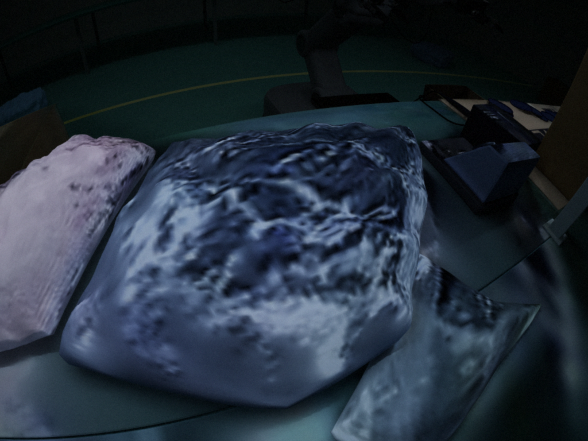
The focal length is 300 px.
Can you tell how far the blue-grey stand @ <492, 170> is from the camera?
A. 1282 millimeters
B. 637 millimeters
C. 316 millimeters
C
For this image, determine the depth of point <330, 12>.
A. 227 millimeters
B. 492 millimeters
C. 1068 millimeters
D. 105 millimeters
C
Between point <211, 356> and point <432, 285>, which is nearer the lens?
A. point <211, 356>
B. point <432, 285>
A
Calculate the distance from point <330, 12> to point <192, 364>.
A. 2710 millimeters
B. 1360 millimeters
B
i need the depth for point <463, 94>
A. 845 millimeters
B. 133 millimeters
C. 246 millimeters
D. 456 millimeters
A
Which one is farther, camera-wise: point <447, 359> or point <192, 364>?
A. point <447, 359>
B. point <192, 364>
A
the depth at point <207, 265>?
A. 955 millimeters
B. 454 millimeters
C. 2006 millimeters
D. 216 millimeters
D
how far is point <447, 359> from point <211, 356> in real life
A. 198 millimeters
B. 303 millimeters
A
